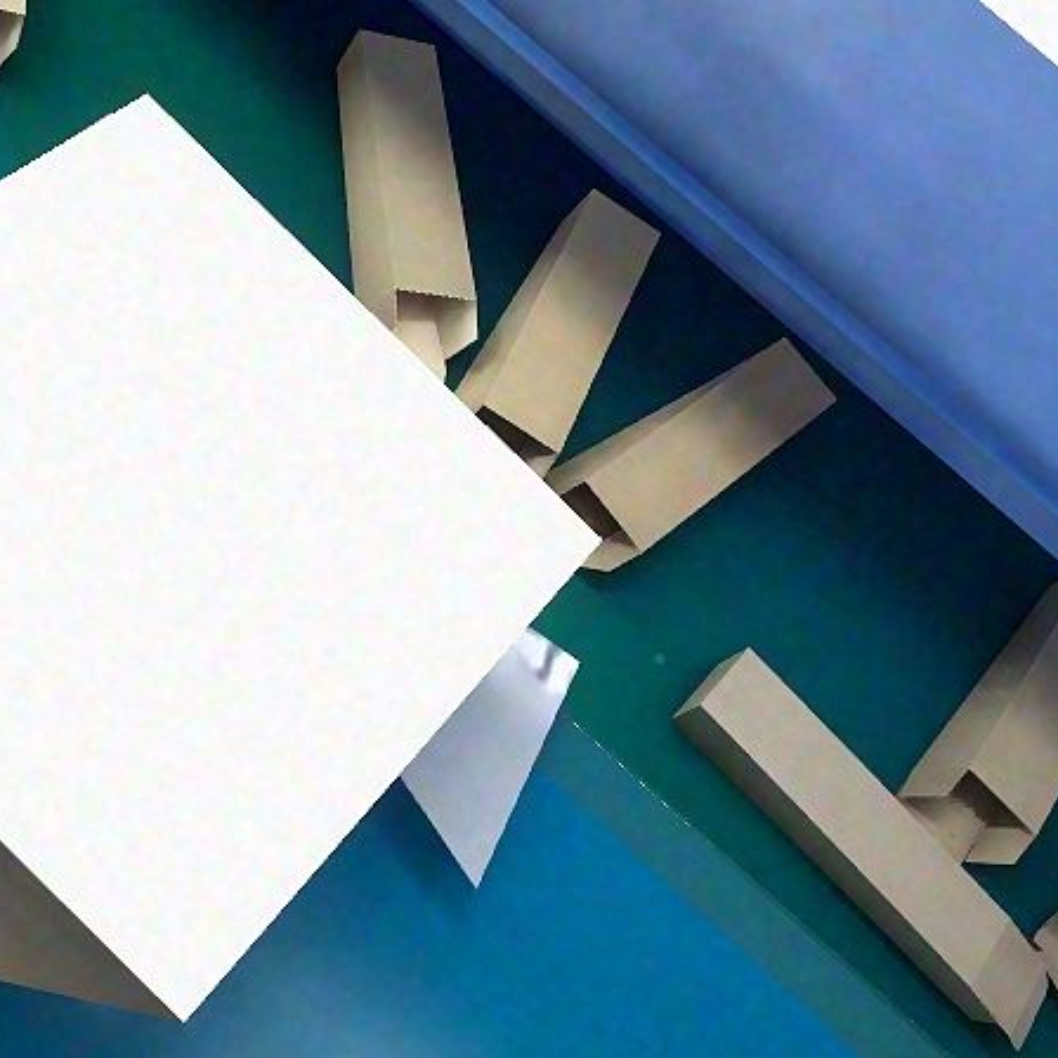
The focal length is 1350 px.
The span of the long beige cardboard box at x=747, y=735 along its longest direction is 31.7 cm.
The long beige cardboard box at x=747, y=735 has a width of 7.2 cm.
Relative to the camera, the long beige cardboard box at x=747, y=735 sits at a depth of 93.0 cm.
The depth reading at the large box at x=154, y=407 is 66.5 cm.
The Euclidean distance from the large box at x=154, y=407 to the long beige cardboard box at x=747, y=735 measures 49.8 cm.
